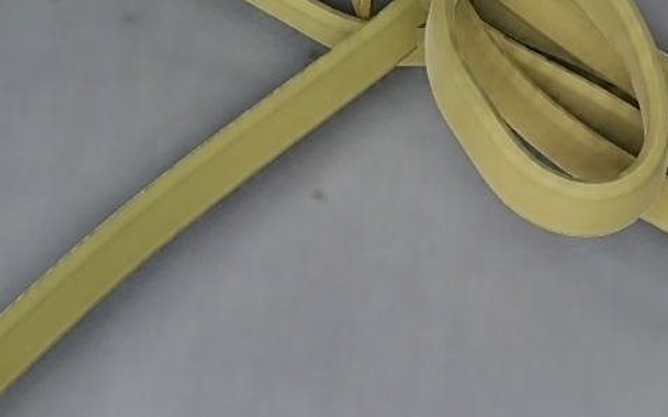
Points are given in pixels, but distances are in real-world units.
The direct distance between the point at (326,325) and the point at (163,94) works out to thirty-six millimetres.
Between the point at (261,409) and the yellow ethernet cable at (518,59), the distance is forty-six millimetres.
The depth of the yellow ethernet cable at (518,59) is two hundred thirty-one millimetres.
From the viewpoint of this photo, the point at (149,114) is two hundred forty-eight millimetres away.
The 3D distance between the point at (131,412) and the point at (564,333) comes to forty-six millimetres.
